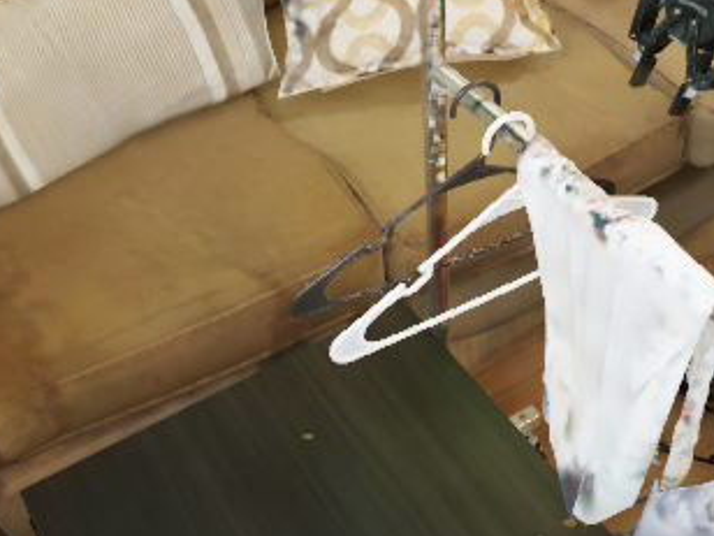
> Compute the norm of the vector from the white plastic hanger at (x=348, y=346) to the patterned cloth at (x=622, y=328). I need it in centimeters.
approx. 28.5 cm
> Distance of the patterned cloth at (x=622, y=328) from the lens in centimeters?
approx. 88.5 cm
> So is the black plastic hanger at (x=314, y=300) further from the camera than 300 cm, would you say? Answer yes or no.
no
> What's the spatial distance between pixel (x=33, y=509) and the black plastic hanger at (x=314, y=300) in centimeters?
approx. 43.8 cm
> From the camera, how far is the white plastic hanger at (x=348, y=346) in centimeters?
approx. 103.7 cm
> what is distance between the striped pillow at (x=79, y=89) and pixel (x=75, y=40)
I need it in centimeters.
approx. 7.5 cm
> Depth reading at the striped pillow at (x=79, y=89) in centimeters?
approx. 156.8 cm
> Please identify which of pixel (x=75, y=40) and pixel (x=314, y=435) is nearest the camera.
pixel (x=314, y=435)
